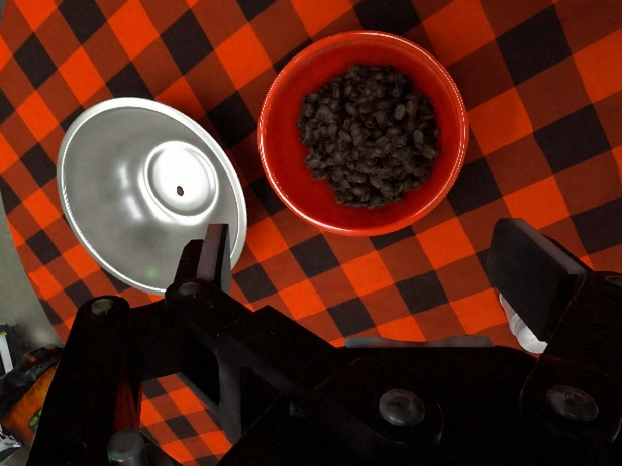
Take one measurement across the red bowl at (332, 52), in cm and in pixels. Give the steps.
Actual size ≈ 16.1 cm
Edge pixels: (257, 133), (468, 133)
Size in the image = 468 - 257 = 211 px
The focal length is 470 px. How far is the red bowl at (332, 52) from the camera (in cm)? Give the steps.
Distance from the camera = focal length · actual size / size in the image = 470 · 16.1 / 211 = 35.9 cm
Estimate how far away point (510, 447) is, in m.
0.07
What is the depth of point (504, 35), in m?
0.36
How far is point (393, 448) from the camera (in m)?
0.07
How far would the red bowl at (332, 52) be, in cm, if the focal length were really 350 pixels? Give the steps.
Distance from the camera = focal length · actual size / size in the image = 350 · 16.1 / 211 = 26.7 cm
